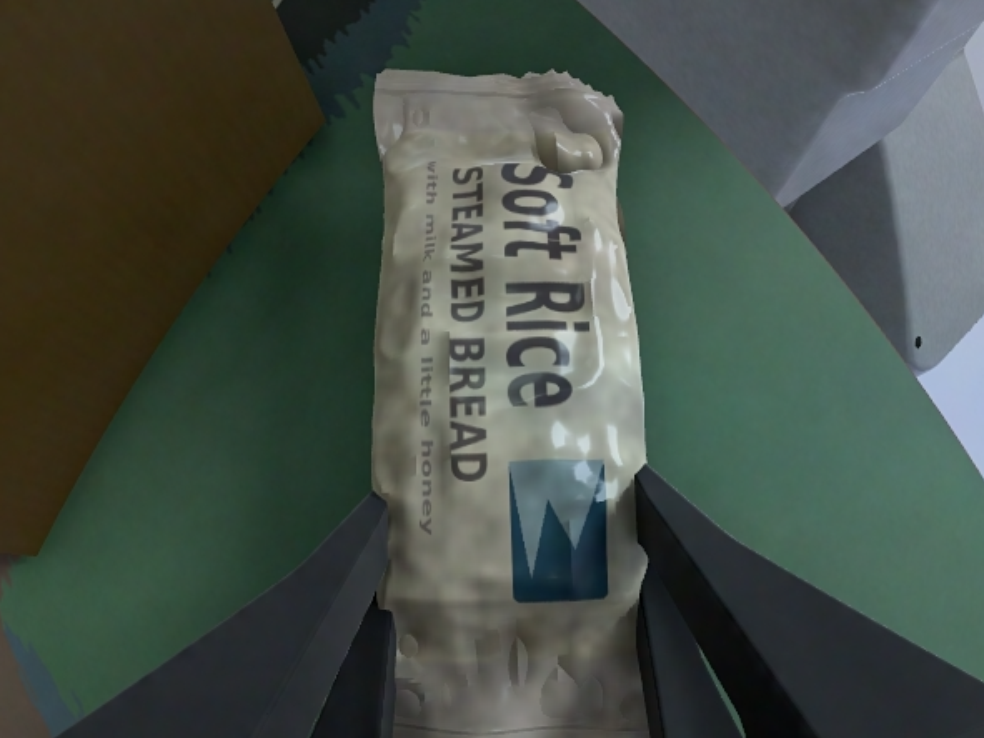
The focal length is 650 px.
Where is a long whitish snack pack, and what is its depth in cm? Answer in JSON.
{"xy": [523, 403], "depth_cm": 9.9}
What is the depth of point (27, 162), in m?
0.091
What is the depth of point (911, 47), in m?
0.174
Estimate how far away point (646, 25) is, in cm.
28.0
